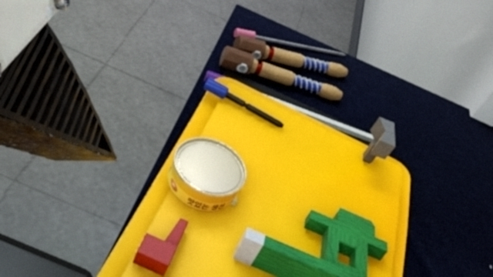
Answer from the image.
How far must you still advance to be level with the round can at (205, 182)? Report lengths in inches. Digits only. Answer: 12.3
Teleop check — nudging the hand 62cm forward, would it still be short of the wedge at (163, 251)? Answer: No.
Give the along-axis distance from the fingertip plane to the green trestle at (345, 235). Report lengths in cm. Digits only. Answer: 36.5
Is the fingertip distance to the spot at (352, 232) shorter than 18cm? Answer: No.
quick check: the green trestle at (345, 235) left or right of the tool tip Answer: right
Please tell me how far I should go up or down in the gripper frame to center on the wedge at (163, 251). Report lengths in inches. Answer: down by 0.7
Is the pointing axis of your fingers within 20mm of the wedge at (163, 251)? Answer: No.
